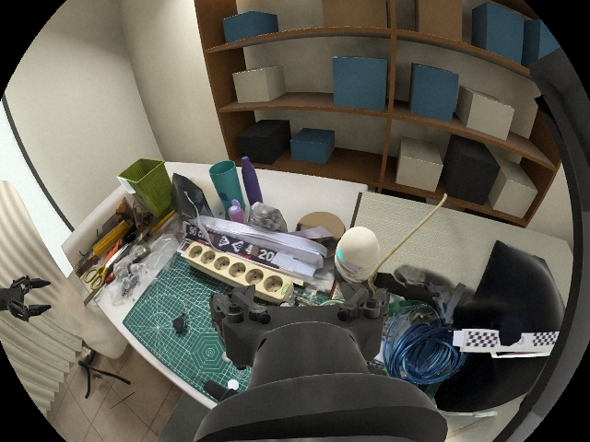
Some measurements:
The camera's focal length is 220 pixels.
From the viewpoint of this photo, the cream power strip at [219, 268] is 48.1 centimeters away.
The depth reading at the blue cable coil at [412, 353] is 26.6 centimeters.
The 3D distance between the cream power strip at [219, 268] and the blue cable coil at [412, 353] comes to 42.9 centimeters.
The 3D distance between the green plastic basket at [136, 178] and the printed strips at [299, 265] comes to 72.0 centimeters.
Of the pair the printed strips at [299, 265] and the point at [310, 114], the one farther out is the point at [310, 114].
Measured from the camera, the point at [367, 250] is 34.2 centimeters away.
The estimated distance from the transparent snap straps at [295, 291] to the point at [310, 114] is 132.1 centimeters.
